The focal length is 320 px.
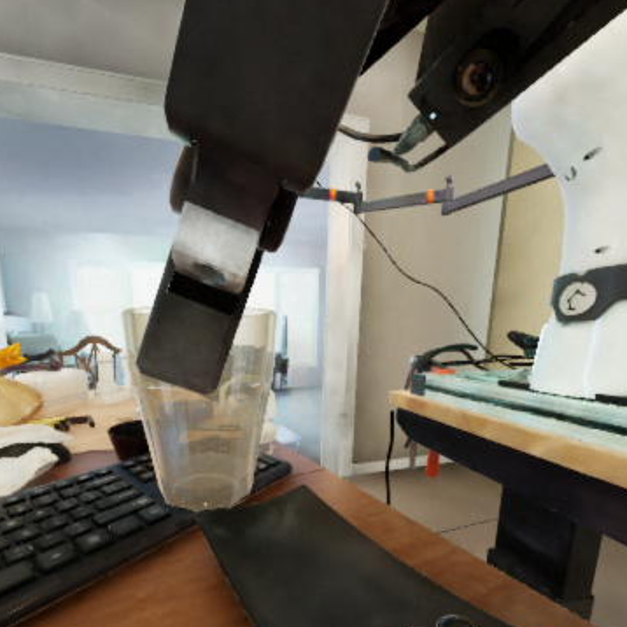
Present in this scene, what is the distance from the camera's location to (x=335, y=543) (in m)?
0.19

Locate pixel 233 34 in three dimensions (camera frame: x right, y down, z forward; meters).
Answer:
(-0.014, -0.036, 0.057)

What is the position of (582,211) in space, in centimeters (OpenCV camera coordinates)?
(27.4, -8.4, 48.3)

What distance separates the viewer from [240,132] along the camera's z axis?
0.193ft

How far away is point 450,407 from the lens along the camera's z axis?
558mm

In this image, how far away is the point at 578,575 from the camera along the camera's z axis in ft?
1.25

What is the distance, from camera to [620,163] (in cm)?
45.6

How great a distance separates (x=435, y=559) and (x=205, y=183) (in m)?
0.27

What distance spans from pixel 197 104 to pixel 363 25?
2.5cm

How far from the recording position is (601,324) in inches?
17.33

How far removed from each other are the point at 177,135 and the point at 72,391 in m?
0.74

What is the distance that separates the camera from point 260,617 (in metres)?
0.12

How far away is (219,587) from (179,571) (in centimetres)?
3.2

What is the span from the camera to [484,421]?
1.608 ft

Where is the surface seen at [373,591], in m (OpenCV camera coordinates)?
(0.033, 0.162, 0.159)

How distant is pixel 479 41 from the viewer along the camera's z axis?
0.586 feet
